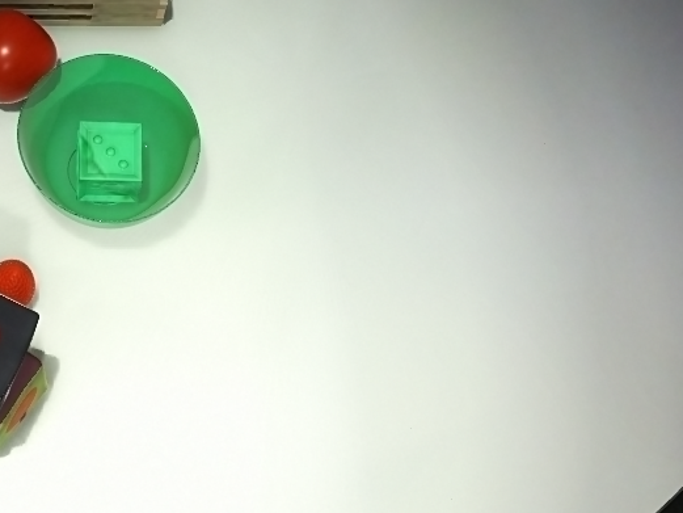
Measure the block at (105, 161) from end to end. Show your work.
Actual size ≈ 5.6 cm
Edge pixels: (76, 161), (142, 161)
Size in the image = 142 − 76 = 66 px
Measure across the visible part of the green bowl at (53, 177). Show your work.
Actual size ≈ 15.2 cm
Edge pixels: (44, 76), (171, 203)
Size in the image = √((171 − 44)² + (203 − 76)²) = 180 px
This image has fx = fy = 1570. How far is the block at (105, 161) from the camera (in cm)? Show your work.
Depth = focal length × actual size ÷ size in the image = 1570 × 5.6 ÷ 66 = 133.2 cm
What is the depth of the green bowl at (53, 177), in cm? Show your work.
Depth = focal length × actual size ÷ size in the image = 1570 × 15.2 ÷ 180 = 132.6 cm
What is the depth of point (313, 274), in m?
1.404
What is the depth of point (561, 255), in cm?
145.2
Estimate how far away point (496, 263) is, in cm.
143.9
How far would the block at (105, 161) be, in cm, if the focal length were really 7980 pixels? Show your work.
Depth = focal length × actual size ÷ size in the image = 7980 × 5.6 ÷ 66 = 677.1 cm
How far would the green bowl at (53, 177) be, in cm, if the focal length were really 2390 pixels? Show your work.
Depth = focal length × actual size ÷ size in the image = 2390 × 15.2 ÷ 180 = 201.8 cm
